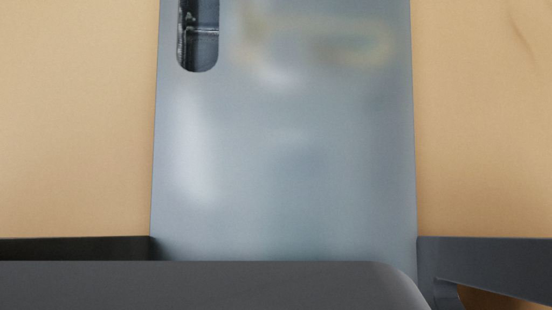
> Tell me how far into the scene the spot at pixel (40, 277) sits, measured from the camera. Tell me briefly.
Roughly 0.042 m.
> is the spot at pixel (312, 189) further away than 0.29 m from cam
No.
> Work out how far the spot at pixel (370, 156) is from the spot at pixel (212, 74). Tell me briefly.
I'd say 0.050 m.
> Estimate the distance between the camera and the spot at pixel (367, 189). Tell me briefly.
Close to 0.123 m.
> What's the z-distance of the spot at pixel (370, 156) from the camera? Tell me briefly.
0.125 m, roughly.
> Depth check: is the spot at pixel (483, 248) in front of the spot at pixel (212, 74) from the camera's point of view?
Yes.
> distance camera the spot at pixel (160, 112)
Tell me briefly.
It's 0.125 m away.
> Distance of the spot at pixel (367, 189) relative to the spot at pixel (483, 248)? Tell me briefly.
I'd say 0.042 m.
